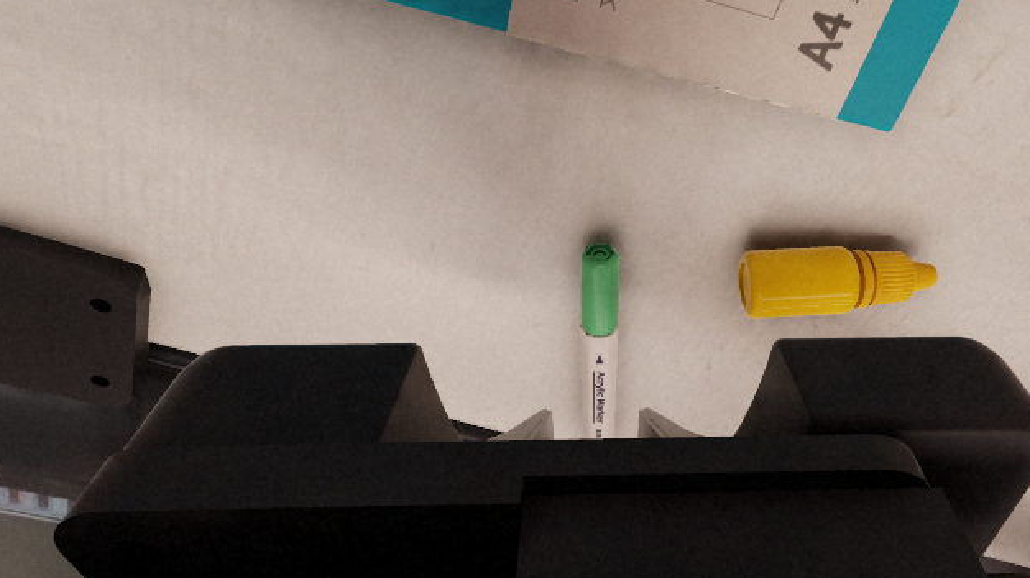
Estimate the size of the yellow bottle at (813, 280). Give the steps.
Actual span ~ 4.3 cm
Edge pixels: (739, 285), (881, 277)
Apparent span = sqrt((881 - 739)**2 + (285 - 277)**2) = 142 px
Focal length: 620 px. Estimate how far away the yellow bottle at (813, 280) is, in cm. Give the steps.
Depth = focal length * actual span / apparent span = 620 * 4.3 / 142 = 18.8 cm
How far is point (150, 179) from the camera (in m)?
0.177
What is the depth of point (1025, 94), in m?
0.170
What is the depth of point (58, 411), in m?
0.243
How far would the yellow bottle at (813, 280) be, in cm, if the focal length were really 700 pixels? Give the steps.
Depth = focal length * actual span / apparent span = 700 * 4.3 / 142 = 21.2 cm
